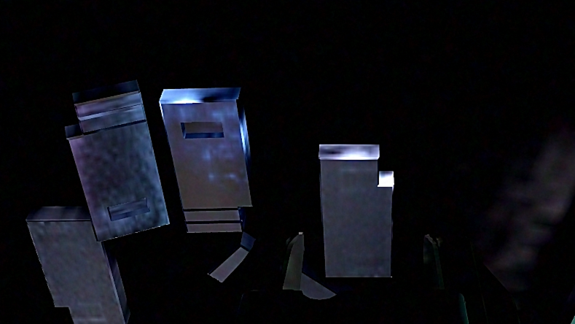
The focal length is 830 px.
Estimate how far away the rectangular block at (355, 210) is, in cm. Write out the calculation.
Actual size ≈ 1.9 cm
Endpoints: (320, 210), (393, 210)
Size in pixels = 393 − 320 = 73 px
Depth = focal length × actual size / size in pixels = 830 × 1.9 / 73 = 21.6 cm
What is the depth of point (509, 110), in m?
0.20
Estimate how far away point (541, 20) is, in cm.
19.0
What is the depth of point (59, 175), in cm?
21.7
